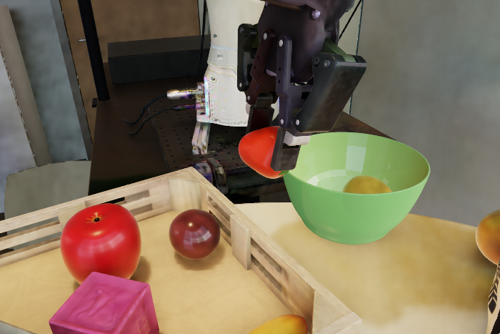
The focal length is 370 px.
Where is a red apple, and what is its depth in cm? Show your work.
Pixel: (108, 227)
Edge pixels: (60, 247), (141, 238)
Size in pixels = √((141 - 60)² + (247 - 238)²) = 81 px
Real size ≈ 7.1 cm
Distance from the camera = focal length × real size / size in pixels = 370 × 7.1 / 81 = 32.4 cm
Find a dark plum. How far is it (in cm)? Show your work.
Pixel: (190, 229)
Edge pixels: (168, 234), (220, 234)
Size in pixels = 220 - 168 = 52 px
Real size ≈ 5.2 cm
Distance from the camera = focal length × real size / size in pixels = 370 × 5.2 / 52 = 37.0 cm
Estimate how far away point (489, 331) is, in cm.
28.8
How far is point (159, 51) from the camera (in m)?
1.271
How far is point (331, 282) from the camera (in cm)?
35.8
